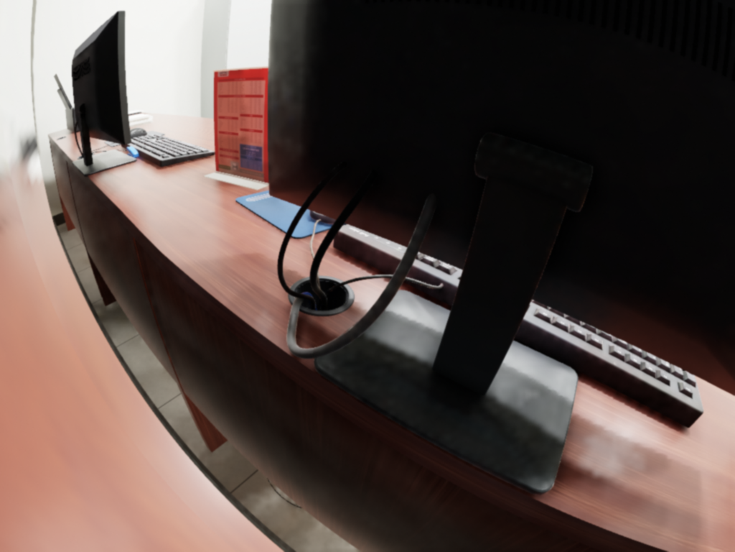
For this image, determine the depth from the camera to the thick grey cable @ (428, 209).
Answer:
Depth: 7.9 inches.
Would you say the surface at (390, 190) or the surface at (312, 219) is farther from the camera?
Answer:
The surface at (312, 219) is more distant.
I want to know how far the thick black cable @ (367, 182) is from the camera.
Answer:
About 8.6 inches from the camera.
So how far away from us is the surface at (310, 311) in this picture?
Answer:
Approximately 11.8 inches.
